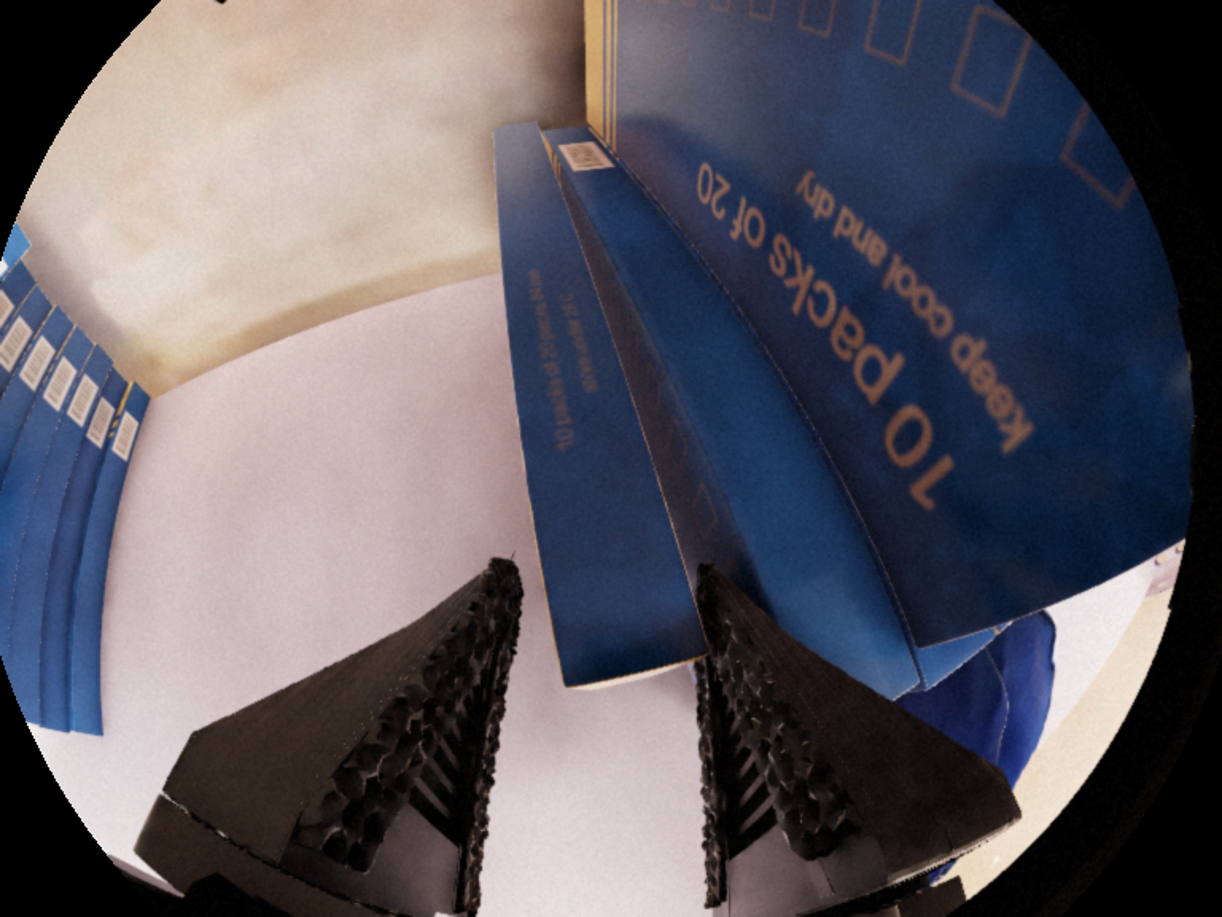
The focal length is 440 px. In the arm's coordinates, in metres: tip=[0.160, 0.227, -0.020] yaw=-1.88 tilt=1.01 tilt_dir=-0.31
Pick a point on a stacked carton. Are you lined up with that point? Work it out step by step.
Stacked carton: at (113, 397)
Spot straight below the gripper: (606, 631)
Gap right in the image: about -0.404 m
Gap up in the image: about 0.100 m
Image right, in the arm's axes = (cos(yaw), sin(yaw)) = (cos(-1.88), sin(-1.88)) = (-0.304, -0.953)
Image up, in the arm's axes = (-sin(yaw), cos(yaw)) = (0.953, -0.304)
Move = gap right * image right + gap up * image up = -0.404 * (-0.304, -0.953) + 0.100 * (0.953, -0.304) = (0.218, 0.355) m
New position = tip + move = (0.160, 0.227) + (0.218, 0.355) = (0.378, 0.582) m
Distance to move = sqrt(0.218^2 + 0.355^2) = 0.417 m
Lined up (within 0.02 m)? 0.417 >= 0.02, so no
